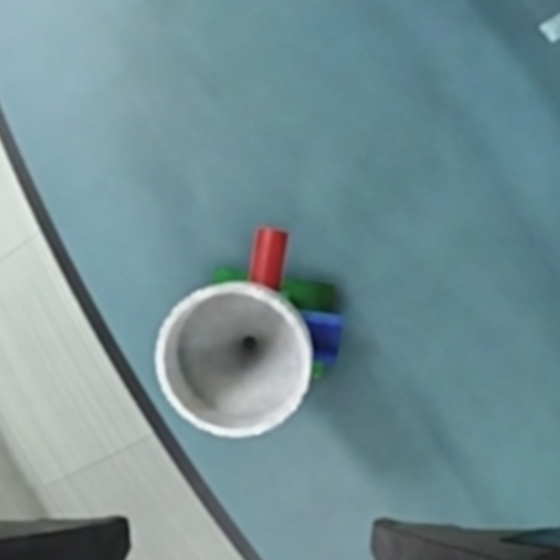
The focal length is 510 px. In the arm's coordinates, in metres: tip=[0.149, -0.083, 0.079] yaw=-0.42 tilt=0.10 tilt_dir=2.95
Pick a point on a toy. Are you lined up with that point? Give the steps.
Toy: pixel (210, 348)
Spot straight below the gripper: (284, 410)
Offset right in the image ≈ -0.020 m
Offset up in the image ≈ 0.045 m
Image right, in the arm's axes = (cos(yaw), sin(yaw)) = (cos(-0.42), sin(-0.42)) = (0.913, -0.408)
Image up, in the arm's axes = (-sin(yaw), cos(yaw)) = (0.408, 0.913)
Move = offset right × image right + offset up × image up = -0.020 × (0.913, -0.408) + 0.045 × (0.408, 0.913) = (0.000, 0.049) m
Goal = tip + move = (0.149, -0.083) + (0.000, 0.049) = (0.149, -0.034) m
Length of the move = √(0.000² + 0.049²) = 0.049 m
Lined up (within 0.02 m)? 0.049 ≥ 0.02, so no
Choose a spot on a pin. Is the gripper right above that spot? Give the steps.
Pin: pixel (265, 253)
Spot straight below the gripper: (284, 410)
Offset right in the image ≈ -0.005 m
Offset up in the image ≈ 0.079 m
Image right, in the arm's axes = (cos(yaw), sin(yaw)) = (cos(-0.42), sin(-0.42)) = (0.913, -0.408)
Image up, in the arm's axes = (-sin(yaw), cos(yaw)) = (0.408, 0.913)
Move = offset right × image right + offset up × image up = -0.005 × (0.913, -0.408) + 0.079 × (0.408, 0.913) = (0.028, 0.074) m
Goal = tip + move = (0.149, -0.083) + (0.028, 0.074) = (0.177, -0.009) m
Length of the move = √(0.028² + 0.074²) = 0.079 m
Lined up (within 0.02 m)? 0.079 ≥ 0.02, so no
